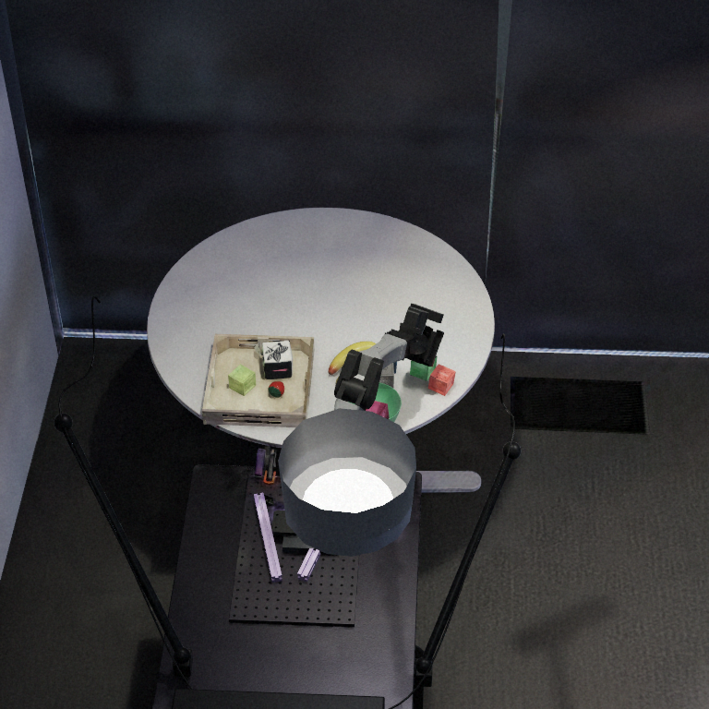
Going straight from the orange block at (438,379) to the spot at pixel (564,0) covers 1.16 metres.
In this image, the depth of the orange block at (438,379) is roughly 4.46 metres.
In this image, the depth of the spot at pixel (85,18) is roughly 4.79 metres.
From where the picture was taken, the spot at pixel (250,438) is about 4.39 metres away.
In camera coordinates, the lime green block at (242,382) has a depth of 4.45 metres.
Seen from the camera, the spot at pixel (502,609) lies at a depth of 4.88 metres.
